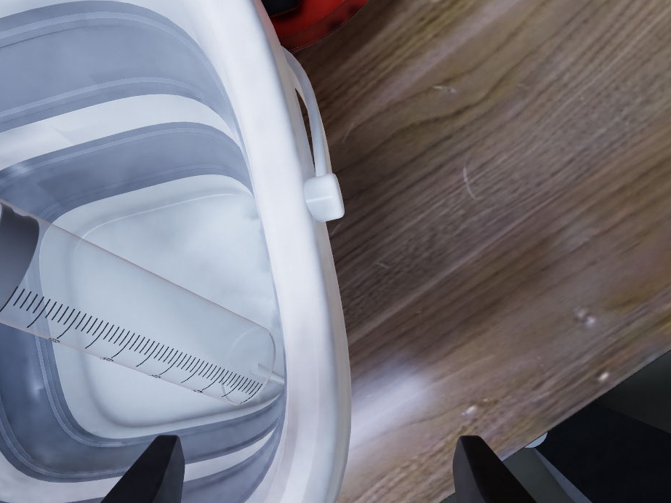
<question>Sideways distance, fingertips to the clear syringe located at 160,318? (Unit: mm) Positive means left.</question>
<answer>+75</answer>
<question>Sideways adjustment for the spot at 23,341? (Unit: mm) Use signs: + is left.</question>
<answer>+170</answer>
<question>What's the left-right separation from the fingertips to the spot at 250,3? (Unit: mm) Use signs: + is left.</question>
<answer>+18</answer>
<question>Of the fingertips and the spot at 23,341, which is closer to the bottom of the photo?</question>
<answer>the fingertips</answer>
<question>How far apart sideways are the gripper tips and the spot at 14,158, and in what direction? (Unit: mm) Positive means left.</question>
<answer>+153</answer>
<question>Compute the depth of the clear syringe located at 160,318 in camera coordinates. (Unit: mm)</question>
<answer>270</answer>
